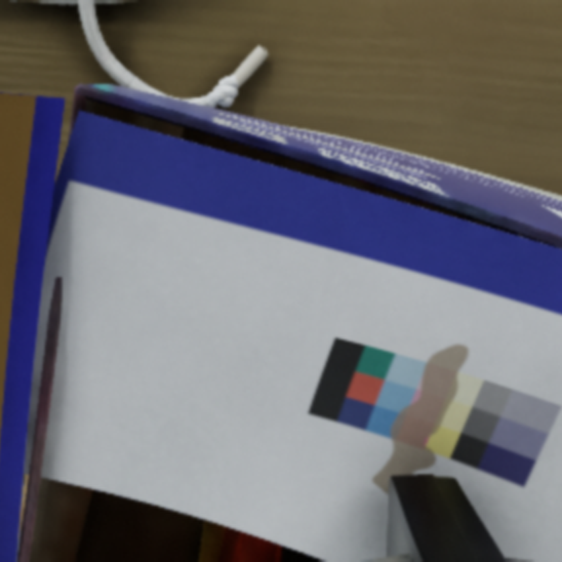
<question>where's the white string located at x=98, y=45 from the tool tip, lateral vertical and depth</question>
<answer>You'd move 8.1 centimeters left, 9.0 centimeters up and 22.3 centimeters forward.</answer>
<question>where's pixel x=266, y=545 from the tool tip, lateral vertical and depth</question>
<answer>You'd move 1.8 centimeters left, 10.2 centimeters down and 20.8 centimeters forward.</answer>
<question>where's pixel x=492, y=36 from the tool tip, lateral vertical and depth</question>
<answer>You'd move 6.9 centimeters right, 9.4 centimeters up and 23.5 centimeters forward.</answer>
